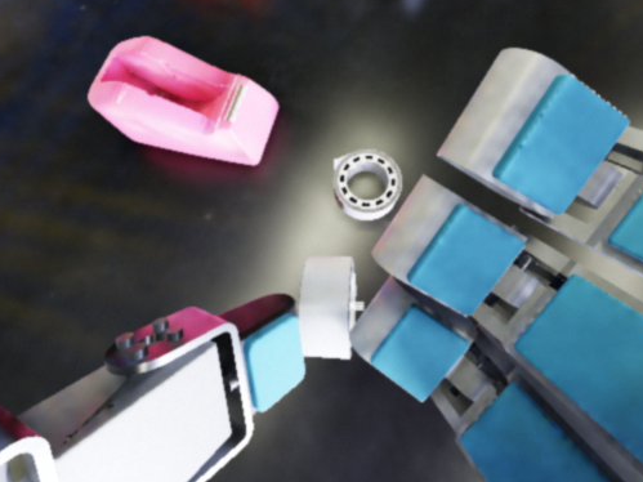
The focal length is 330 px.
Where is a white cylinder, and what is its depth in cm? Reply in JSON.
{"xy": [321, 327], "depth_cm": 10.4}
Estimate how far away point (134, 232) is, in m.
0.207
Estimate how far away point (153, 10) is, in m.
0.266
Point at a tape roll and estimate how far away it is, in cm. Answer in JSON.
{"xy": [366, 163], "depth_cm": 20.1}
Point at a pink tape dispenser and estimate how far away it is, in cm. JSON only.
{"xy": [151, 101], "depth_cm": 18.8}
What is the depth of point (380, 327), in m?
0.095
